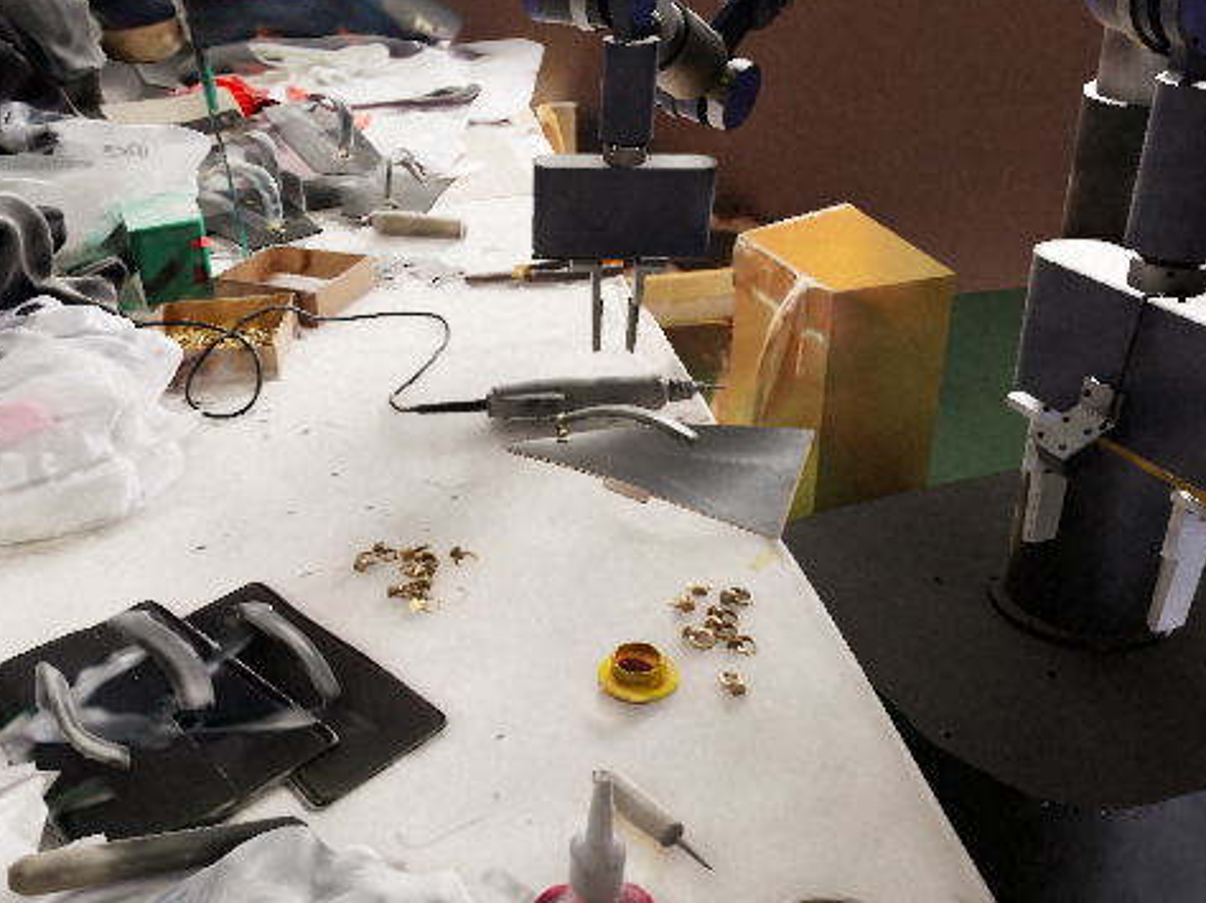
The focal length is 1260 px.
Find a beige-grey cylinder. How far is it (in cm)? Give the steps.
Position in the image: (421, 225)
Edge pixels: (361, 222), (467, 228)
Span in the image = √((467 − 361)² + (228 − 222)²) = 106 px
Actual span ≈ 14.8 cm
Depth = focal length × actual span / span in the image = 1260 × 14.8 / 106 = 175.9 cm
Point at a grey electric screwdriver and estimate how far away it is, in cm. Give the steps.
Position in the image: (522, 392)
Edge pixels: (486, 401), (725, 387)
Span in the image = √((725 − 486)² + (401 − 387)²) = 239 px
Actual span ≈ 22.4 cm
Depth = focal length × actual span / span in the image = 1260 × 22.4 / 239 = 118.1 cm
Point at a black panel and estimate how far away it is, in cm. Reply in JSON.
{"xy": [263, 754], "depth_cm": 79.3}
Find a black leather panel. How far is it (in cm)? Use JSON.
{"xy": [688, 471], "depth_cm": 102.8}
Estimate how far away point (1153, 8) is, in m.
0.604
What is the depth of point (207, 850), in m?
0.671
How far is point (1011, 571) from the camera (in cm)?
143.6
